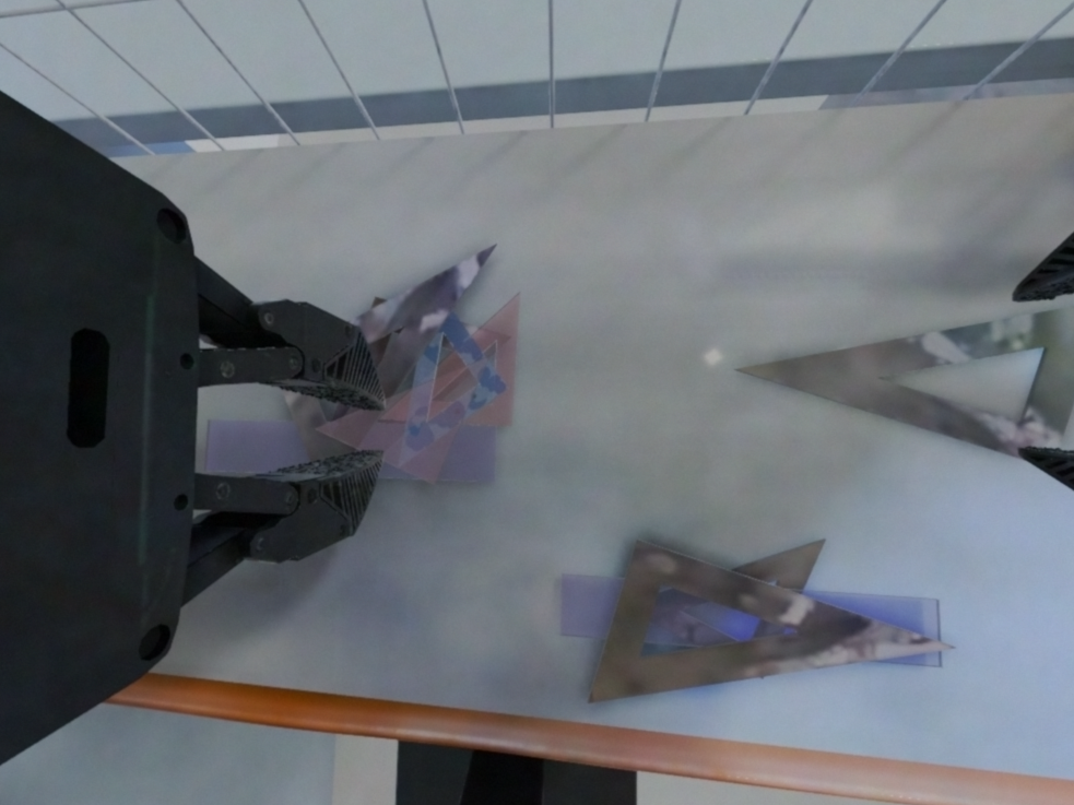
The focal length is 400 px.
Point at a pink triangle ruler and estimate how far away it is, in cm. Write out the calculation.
Location: (451, 392)
Opposite edges: (402, 392), (438, 476)
Span in the image = √((438 - 402)² + (476 - 392)²) = 91 px
Physical span ≈ 4.6 cm
Depth = focal length · physical span / span in the image = 400 · 4.6 / 91 = 20.2 cm
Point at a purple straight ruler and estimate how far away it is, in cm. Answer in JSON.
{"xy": [273, 445], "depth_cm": 21.7}
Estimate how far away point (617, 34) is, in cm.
21.5
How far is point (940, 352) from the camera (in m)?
0.18
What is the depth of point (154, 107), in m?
0.25
